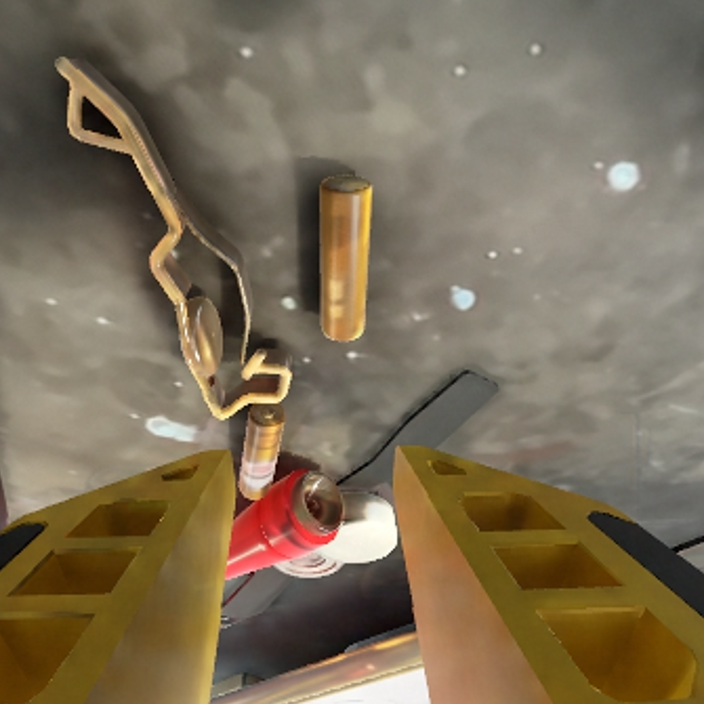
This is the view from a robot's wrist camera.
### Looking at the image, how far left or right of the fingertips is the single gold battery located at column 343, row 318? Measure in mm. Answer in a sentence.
I'd say 11mm to the right.

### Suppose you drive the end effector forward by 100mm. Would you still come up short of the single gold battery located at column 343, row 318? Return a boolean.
false

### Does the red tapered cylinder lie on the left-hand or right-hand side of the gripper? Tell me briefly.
Easy: left.

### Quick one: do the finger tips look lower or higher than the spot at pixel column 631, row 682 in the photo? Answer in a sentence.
The finger tips are higher in the photo.

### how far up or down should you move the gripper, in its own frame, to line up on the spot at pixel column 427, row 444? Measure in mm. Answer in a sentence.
For the arm to point straight at the spot at pixel column 427, row 444, its up/down shift in the gripper frame is 65mm down.

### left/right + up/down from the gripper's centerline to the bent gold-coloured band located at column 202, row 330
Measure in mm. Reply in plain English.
32mm to the left and 4mm up to line up with the bent gold-coloured band located at column 202, row 330.

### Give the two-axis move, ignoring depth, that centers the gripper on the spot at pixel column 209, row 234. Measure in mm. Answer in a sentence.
Translate 29mm to the left and 30mm up.

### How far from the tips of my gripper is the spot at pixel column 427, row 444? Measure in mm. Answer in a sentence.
The spot at pixel column 427, row 444 is 111mm away.

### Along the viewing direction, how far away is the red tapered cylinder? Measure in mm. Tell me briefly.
185mm or so.

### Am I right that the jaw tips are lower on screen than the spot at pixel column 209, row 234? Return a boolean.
True.

